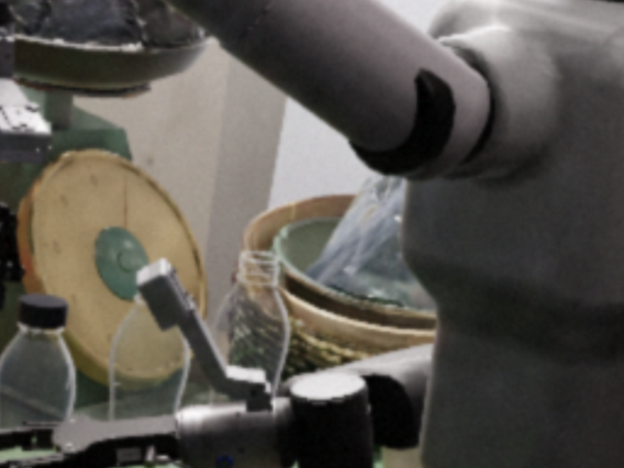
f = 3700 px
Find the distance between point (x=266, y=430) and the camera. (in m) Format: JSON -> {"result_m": 2.82}
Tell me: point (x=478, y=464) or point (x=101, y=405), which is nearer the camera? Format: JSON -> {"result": "point (x=478, y=464)"}
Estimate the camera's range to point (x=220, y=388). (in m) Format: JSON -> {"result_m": 2.82}
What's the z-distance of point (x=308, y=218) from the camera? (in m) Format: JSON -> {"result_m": 3.56}
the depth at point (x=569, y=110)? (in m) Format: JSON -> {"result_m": 2.57}
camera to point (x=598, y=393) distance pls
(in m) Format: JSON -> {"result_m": 2.66}
